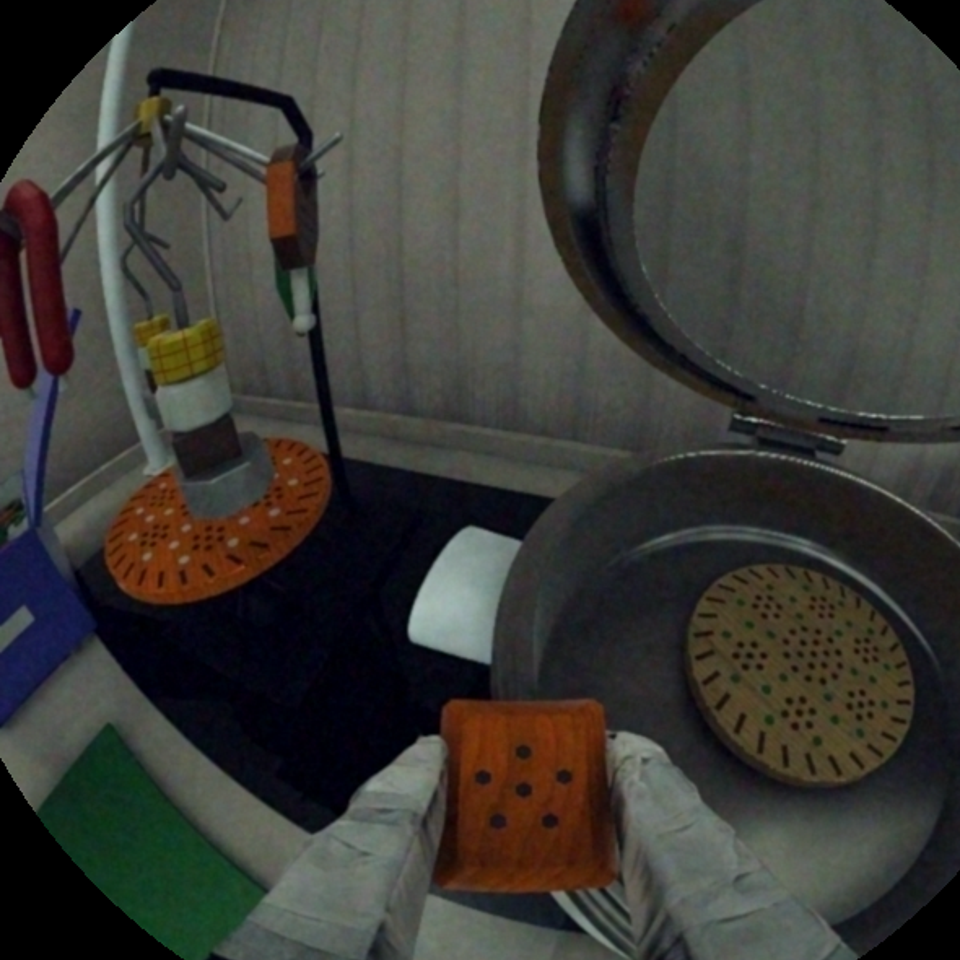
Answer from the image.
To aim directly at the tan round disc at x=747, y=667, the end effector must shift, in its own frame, down.
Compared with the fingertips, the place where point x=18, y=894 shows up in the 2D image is lower.
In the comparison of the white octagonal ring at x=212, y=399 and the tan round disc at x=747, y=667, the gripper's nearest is the white octagonal ring.
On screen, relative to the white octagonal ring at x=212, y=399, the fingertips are lower.
